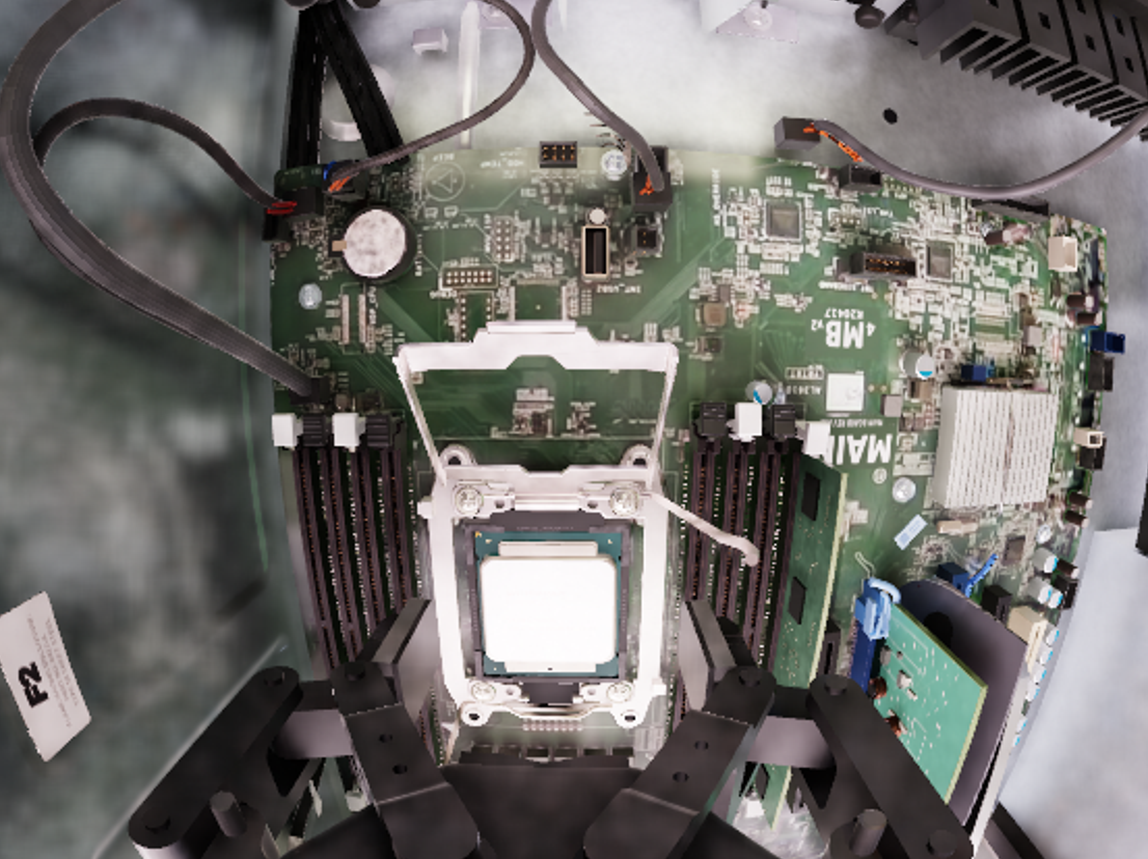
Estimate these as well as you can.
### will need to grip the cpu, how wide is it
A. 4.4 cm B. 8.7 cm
A. 4.4 cm

